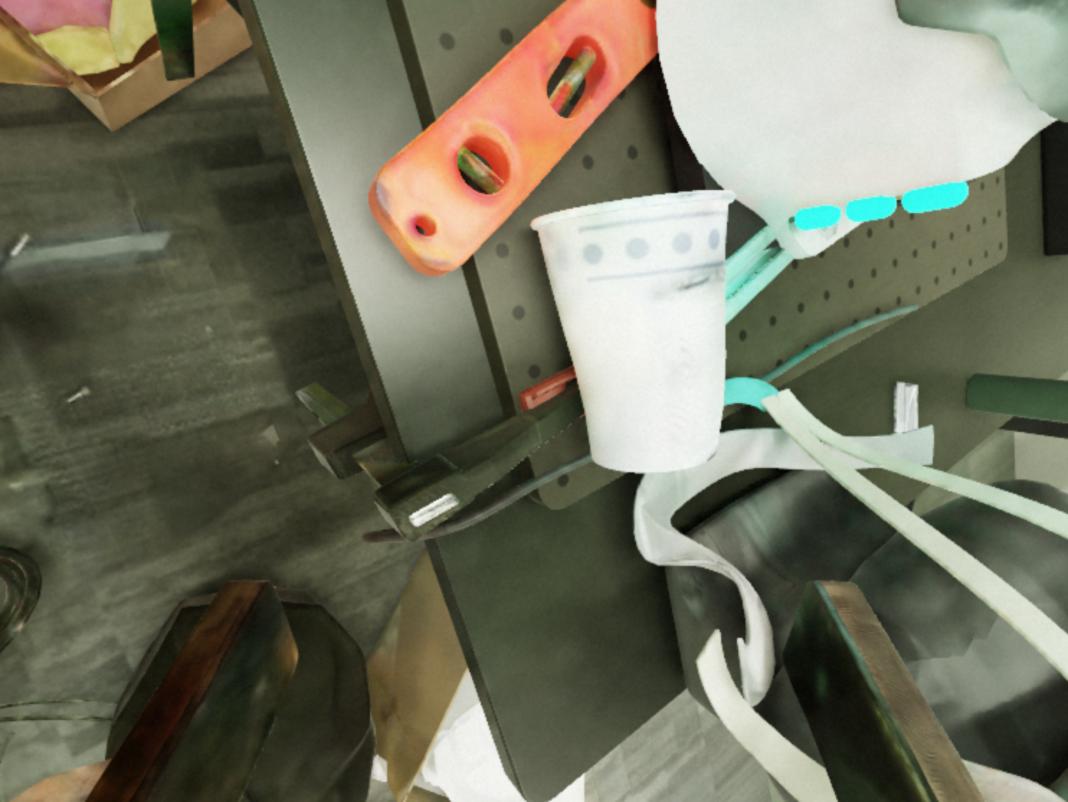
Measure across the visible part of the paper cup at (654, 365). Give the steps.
Physical size ≈ 9.4 cm
Edge pixels: (630, 198), (669, 470)
Apparent size = √((669 - 630)² + (470 - 198)²) = 275 px
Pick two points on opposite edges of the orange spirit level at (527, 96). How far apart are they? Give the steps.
Physical size ≈ 3.9 cm
Edge pixels: (497, 63), (571, 145)
Apparent size = √((571 - 497)² + (145 - 63)²) = 110 px
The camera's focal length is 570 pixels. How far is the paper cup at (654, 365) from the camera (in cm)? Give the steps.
Depth = focal length × physical size / apparent size = 570 × 9.4 / 275 = 19.5 cm
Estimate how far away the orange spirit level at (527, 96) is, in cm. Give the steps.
Depth = focal length × physical size / apparent size = 570 × 3.9 / 110 = 20.2 cm
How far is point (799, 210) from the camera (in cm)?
24.8
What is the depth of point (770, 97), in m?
0.206
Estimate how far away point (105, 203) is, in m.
0.768
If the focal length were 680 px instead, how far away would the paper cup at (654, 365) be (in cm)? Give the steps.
Depth = focal length × physical size / apparent size = 680 × 9.4 / 275 = 23.2 cm
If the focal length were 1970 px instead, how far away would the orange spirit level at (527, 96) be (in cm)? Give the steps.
Depth = focal length × physical size / apparent size = 1970 × 3.9 / 110 = 69.8 cm
